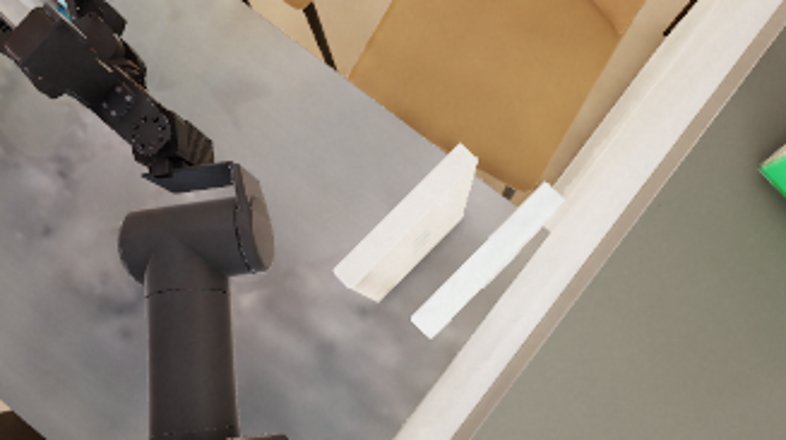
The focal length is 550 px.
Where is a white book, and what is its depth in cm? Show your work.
Position in the image: (441, 183)
Edge pixels: (353, 288), (475, 166)
Size in the image = √((475 − 353)² + (288 − 166)²) = 173 px
Physical size ≈ 14.6 cm
Depth = focal length × physical size ÷ size in the image = 550 × 14.6 ÷ 173 = 46.4 cm
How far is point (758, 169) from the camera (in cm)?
24.4
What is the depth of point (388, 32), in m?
0.979
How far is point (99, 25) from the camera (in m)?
0.502
